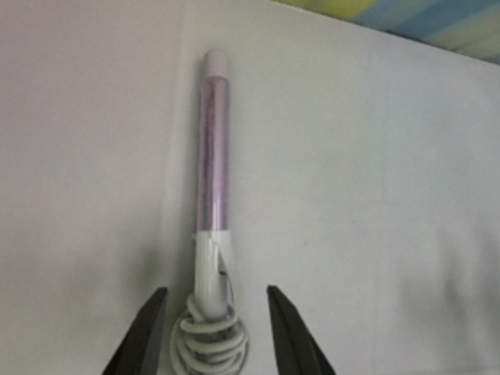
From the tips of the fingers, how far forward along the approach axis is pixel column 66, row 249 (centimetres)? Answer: Approximately 6.3 cm.
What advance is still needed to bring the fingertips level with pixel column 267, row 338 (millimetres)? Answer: 45 mm from the fingertips.
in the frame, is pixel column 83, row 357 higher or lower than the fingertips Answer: In the frame, pixel column 83, row 357 appears lower than the fingertips.
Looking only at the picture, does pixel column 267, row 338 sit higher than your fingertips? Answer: No.
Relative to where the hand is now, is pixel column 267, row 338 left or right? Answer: Pretty sure it's right.
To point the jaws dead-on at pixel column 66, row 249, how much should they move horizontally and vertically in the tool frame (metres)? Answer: The gripper should go 0.135 m left and 0.037 m down.
